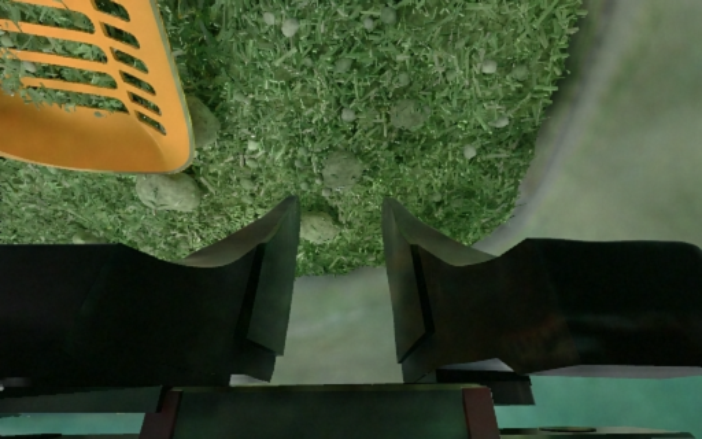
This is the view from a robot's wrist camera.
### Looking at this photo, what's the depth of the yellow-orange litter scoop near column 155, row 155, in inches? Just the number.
5.4

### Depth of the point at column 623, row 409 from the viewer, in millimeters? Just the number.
123

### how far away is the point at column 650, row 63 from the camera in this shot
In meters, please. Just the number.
0.110

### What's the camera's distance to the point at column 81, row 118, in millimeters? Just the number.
142

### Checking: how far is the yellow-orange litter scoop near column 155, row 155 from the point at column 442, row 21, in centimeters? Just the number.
13.3

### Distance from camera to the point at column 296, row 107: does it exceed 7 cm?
Yes.

